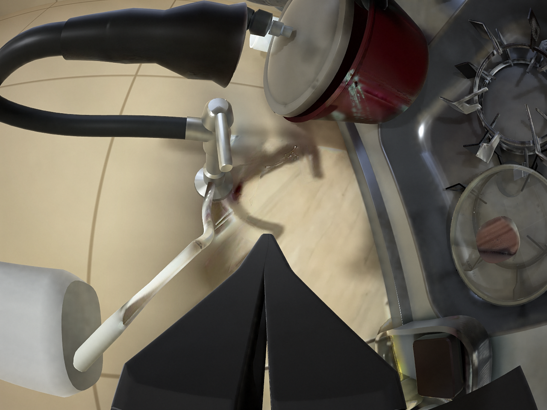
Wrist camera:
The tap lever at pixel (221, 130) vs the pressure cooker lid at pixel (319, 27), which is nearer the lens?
the tap lever

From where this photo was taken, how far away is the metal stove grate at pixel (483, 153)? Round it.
~23 centimetres

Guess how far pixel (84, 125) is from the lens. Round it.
~17 centimetres

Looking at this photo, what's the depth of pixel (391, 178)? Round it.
~37 centimetres

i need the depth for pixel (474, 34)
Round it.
~23 centimetres

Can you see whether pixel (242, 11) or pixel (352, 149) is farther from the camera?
pixel (352, 149)

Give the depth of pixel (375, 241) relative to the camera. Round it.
~38 centimetres

